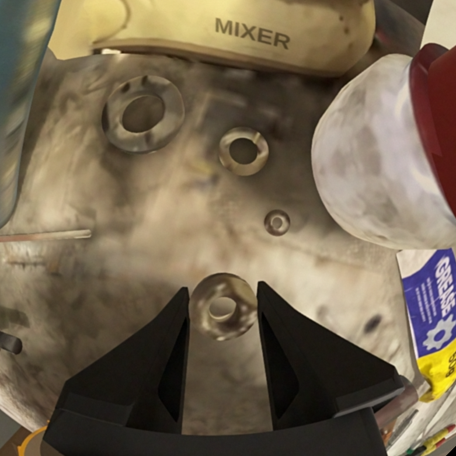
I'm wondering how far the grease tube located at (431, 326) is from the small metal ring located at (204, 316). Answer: about 223 mm
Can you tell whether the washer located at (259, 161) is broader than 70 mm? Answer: no
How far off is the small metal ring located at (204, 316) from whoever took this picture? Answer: about 105 mm
